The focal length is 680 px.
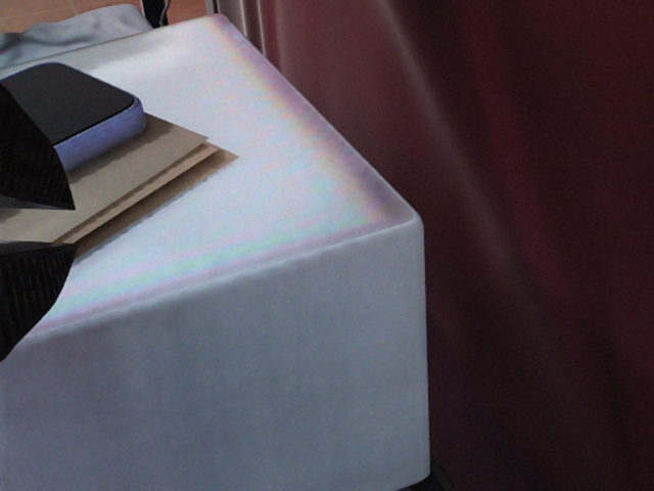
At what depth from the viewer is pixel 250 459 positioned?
27.4cm

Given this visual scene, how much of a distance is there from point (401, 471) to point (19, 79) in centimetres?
24.5

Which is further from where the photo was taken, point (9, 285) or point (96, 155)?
point (96, 155)

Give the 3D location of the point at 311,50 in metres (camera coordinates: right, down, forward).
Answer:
(-0.020, -0.251, 0.882)

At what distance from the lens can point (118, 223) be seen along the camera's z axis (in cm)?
24.7

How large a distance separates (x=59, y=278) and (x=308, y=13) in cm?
75.6

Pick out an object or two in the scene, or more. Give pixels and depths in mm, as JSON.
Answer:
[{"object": "brown envelope", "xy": [202, 152], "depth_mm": 271}]

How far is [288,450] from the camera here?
0.279 metres

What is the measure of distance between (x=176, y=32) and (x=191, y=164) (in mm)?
151

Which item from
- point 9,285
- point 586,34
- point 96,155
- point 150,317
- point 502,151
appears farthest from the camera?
point 502,151

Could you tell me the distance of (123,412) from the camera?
23.6 cm

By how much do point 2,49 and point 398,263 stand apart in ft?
2.480

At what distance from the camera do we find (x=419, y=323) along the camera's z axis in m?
0.264

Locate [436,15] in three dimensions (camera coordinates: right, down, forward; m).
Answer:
(0.089, -0.186, 0.554)

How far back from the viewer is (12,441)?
226mm

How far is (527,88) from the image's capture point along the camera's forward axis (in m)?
0.494

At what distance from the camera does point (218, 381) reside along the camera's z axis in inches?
9.59
